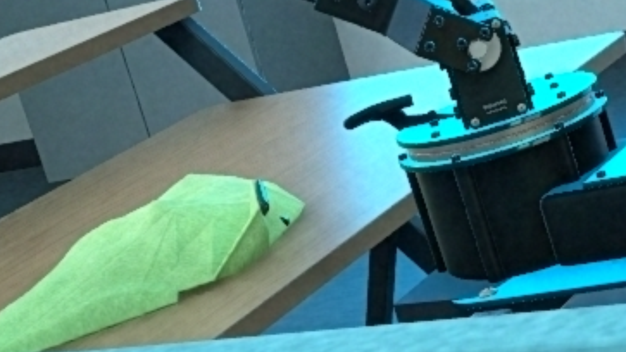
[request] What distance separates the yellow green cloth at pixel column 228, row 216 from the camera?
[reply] ~3.5 ft
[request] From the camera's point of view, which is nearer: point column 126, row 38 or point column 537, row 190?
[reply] Point column 537, row 190
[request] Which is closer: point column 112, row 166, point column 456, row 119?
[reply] Point column 456, row 119
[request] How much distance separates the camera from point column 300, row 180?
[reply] ~4.0 ft
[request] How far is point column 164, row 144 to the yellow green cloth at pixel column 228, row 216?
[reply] ~1.5 ft
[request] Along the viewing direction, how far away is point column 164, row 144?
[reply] ~5.0 ft
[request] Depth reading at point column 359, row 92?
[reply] ~4.9 ft
